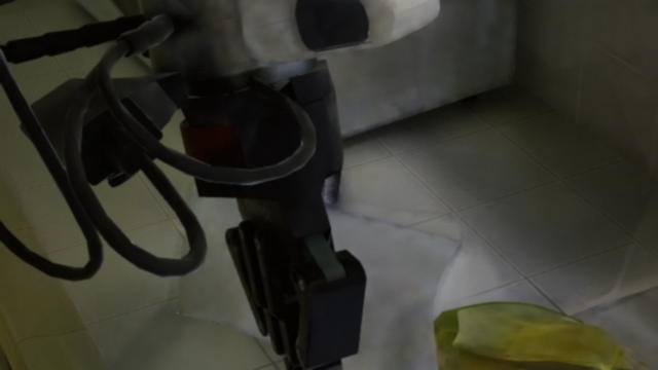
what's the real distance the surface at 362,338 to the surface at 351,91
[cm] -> 31.5
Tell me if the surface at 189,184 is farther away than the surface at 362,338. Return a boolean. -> true
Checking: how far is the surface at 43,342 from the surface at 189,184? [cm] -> 24.9
